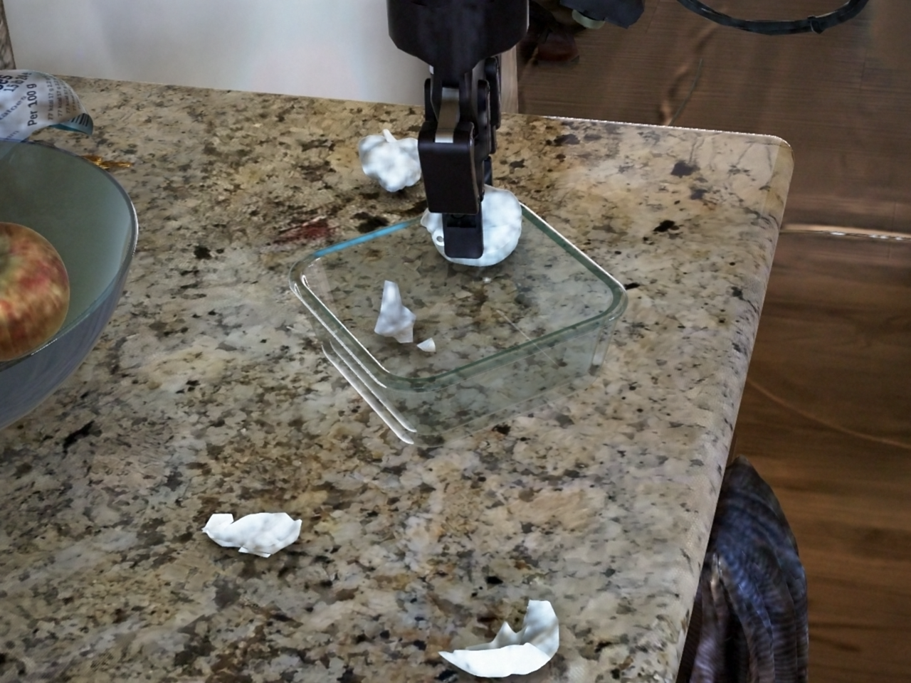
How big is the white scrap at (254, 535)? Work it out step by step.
Real size ≈ 4.9 cm
Opposite edges: (208, 535), (298, 535)
Size in the image = 298 - 208 = 90 px
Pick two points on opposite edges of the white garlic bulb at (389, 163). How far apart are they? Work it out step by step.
Real size ≈ 4.5 cm
Opposite edges: (386, 129), (393, 192)
Size in the image = √((393 - 386)² + (192 - 129)²) = 63 px
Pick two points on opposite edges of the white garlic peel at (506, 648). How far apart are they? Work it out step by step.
Real size ≈ 5.2 cm
Opposite edges: (467, 671), (558, 620)
Size in the image = √((558 - 467)² + (671 - 620)²) = 104 px
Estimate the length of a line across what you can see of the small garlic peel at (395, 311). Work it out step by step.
Real size ≈ 2.4 cm
Opposite edges: (380, 308), (416, 316)
Size in the image = √((416 - 380)² + (316 - 308)²) = 37 px
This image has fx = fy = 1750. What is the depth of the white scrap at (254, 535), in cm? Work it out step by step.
Depth = focal length · real size / size in the image = 1750 · 4.9 / 90 = 95.3 cm
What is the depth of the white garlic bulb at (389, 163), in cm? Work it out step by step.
Depth = focal length · real size / size in the image = 1750 · 4.5 / 63 = 125.0 cm
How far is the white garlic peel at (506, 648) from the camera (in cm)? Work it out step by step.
Depth = focal length · real size / size in the image = 1750 · 5.2 / 104 = 87.5 cm
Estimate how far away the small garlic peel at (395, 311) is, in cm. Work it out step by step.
Depth = focal length · real size / size in the image = 1750 · 2.4 / 37 = 113.5 cm
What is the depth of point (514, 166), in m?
1.270
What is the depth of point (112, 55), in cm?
166.3
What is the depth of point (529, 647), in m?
0.837
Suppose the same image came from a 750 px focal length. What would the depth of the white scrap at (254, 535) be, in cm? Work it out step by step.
Depth = focal length · real size / size in the image = 750 · 4.9 / 90 = 40.8 cm
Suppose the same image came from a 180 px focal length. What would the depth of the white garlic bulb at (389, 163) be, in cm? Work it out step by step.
Depth = focal length · real size / size in the image = 180 · 4.5 / 63 = 12.9 cm
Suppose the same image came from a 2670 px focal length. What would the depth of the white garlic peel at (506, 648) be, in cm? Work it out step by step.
Depth = focal length · real size / size in the image = 2670 · 5.2 / 104 = 133.5 cm
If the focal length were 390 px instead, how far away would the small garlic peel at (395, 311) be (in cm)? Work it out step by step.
Depth = focal length · real size / size in the image = 390 · 2.4 / 37 = 25.3 cm
